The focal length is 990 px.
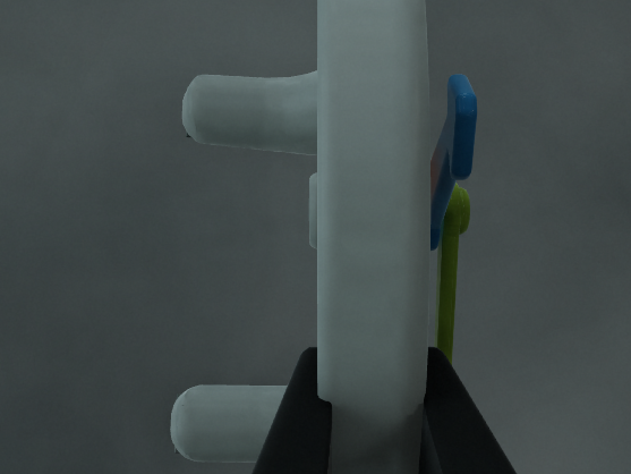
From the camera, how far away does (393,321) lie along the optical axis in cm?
10.0

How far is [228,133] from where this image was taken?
180mm

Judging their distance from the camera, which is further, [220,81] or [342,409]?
[220,81]

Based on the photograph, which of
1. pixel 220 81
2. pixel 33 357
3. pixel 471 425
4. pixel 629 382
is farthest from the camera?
pixel 629 382

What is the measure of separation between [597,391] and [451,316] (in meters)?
0.147

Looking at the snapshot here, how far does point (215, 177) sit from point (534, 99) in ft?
0.328

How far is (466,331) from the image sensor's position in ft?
0.883

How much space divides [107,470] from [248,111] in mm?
101

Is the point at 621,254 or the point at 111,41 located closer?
the point at 111,41

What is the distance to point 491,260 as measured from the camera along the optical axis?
27.6 cm

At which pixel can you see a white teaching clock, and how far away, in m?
(381, 227), 0.098 m

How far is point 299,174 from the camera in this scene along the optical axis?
26.4 cm

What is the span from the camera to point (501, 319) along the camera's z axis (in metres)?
0.273

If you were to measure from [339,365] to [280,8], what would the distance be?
0.188 m

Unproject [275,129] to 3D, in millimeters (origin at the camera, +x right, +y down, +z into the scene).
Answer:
(-7, -19, 180)

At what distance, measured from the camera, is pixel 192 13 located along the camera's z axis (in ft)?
0.867

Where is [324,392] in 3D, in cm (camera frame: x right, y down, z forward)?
(0.1, 1.6, 10.3)

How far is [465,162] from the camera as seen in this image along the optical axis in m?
0.109
